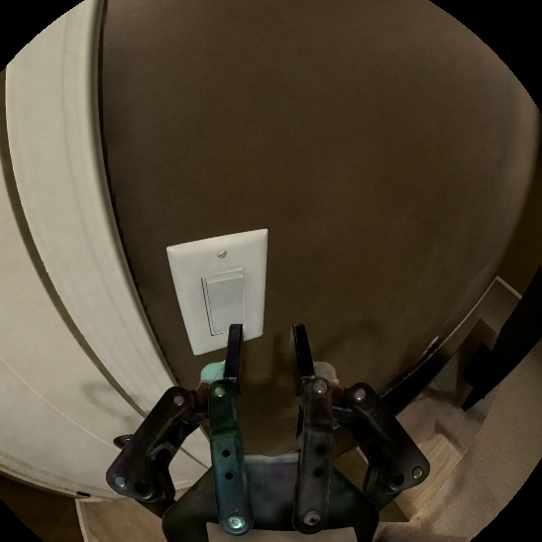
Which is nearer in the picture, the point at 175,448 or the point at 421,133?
the point at 175,448

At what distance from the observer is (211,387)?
8.9 centimetres

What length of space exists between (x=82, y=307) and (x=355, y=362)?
0.486 m

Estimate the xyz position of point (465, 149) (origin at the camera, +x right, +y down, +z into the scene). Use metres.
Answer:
(0.324, -0.206, 0.247)

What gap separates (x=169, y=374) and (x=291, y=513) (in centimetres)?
18.4

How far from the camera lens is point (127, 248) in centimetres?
12.7

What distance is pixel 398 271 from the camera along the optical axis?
315 mm

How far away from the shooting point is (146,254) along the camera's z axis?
0.445ft

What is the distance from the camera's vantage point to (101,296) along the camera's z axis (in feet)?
0.397

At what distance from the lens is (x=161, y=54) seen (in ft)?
0.246

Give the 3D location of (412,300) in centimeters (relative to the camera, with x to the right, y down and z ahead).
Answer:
(30.4, 5.8, 42.4)

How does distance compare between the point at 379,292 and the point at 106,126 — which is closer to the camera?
the point at 106,126

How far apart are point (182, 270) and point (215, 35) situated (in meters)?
0.156

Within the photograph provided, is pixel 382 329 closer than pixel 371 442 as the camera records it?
No

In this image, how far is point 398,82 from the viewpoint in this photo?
14.3 centimetres

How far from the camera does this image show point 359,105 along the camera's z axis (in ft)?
0.472

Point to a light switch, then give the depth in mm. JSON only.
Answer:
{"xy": [230, 288], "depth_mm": 170}

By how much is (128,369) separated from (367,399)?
0.192 m
